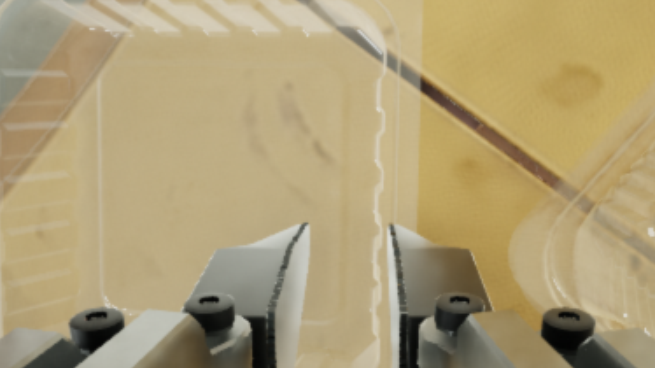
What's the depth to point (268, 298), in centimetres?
Looks like 10.4 cm.
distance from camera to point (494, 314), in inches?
Around 3.1 in.
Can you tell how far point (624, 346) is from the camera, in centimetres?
That's 7.1 cm.
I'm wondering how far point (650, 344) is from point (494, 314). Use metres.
About 0.016 m apart.
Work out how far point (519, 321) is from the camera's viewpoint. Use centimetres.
I'd say 7.7 cm.
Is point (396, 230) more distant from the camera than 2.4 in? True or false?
True.
